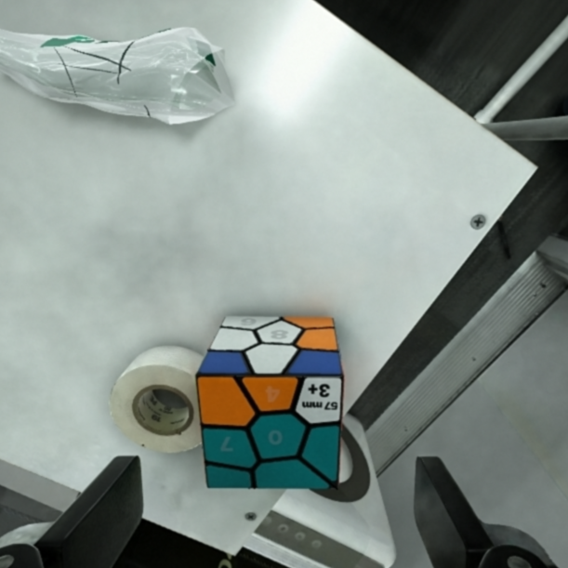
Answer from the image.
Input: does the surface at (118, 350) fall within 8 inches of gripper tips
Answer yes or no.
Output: yes
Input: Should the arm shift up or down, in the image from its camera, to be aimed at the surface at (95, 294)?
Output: up
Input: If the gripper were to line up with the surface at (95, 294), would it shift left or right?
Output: left
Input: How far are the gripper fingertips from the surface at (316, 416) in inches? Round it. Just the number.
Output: 1
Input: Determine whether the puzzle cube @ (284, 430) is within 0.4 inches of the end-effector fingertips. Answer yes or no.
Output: no
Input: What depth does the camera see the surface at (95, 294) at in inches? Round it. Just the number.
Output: 8
